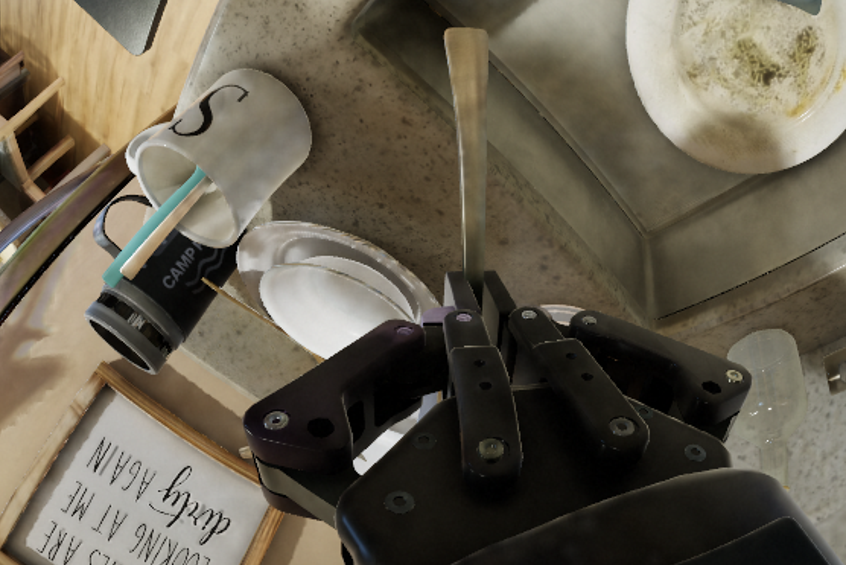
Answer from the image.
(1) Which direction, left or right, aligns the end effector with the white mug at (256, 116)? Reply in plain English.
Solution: Relative to the gripper, the white mug at (256, 116) is on the left.
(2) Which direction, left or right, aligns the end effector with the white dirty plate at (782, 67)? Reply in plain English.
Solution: Relative to the gripper, the white dirty plate at (782, 67) is on the right.
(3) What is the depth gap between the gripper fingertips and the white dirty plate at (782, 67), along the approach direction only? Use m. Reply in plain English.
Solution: The approach-axis offset between the TCP and the white dirty plate at (782, 67) is 0.133 m.
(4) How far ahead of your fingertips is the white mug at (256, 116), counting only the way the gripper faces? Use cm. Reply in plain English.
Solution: Measured along the approach axis, the fingertips are short of the white mug at (256, 116) by 13.0 cm.
